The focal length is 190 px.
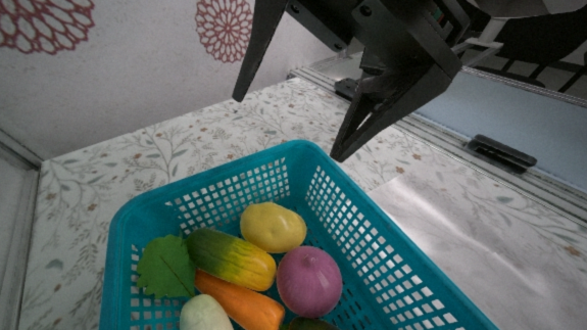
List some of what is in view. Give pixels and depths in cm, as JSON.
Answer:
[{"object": "purple onion", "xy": [306, 294], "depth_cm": 19.1}, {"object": "orange carrot", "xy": [248, 303], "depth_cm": 20.0}, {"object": "blue plastic basket", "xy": [138, 230], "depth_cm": 20.3}, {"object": "yellow potato", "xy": [283, 237], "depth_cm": 23.8}, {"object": "black block", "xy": [500, 156], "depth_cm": 41.1}]

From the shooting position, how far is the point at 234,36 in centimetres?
54.1

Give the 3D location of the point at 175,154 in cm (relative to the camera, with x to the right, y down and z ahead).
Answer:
(-26.4, -2.2, 40.6)

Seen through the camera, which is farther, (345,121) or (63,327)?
(63,327)

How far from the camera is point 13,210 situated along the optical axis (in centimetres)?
32.2

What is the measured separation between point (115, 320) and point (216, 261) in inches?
3.65

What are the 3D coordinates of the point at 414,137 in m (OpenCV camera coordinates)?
(0.288, -0.066, 0.471)

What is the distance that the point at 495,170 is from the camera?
1.326 ft

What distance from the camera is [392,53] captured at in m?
0.123

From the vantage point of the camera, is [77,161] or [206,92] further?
[206,92]

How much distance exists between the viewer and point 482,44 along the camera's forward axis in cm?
98.3

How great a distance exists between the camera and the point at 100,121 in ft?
1.485

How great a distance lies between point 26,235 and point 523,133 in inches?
41.24

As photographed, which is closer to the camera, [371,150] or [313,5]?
[313,5]

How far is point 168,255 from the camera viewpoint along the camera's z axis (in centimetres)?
19.1

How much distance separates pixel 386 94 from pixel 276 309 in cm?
22.8

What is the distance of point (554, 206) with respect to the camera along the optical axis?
35.6cm

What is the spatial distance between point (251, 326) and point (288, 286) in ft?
0.175
